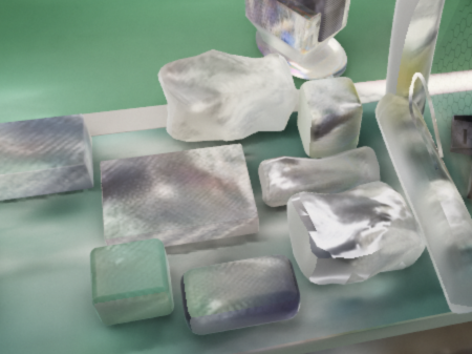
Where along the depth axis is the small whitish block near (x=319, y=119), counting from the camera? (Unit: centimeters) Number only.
78.1
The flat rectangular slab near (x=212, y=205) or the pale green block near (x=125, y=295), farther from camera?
flat rectangular slab
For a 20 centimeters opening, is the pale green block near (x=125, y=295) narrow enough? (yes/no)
Yes.
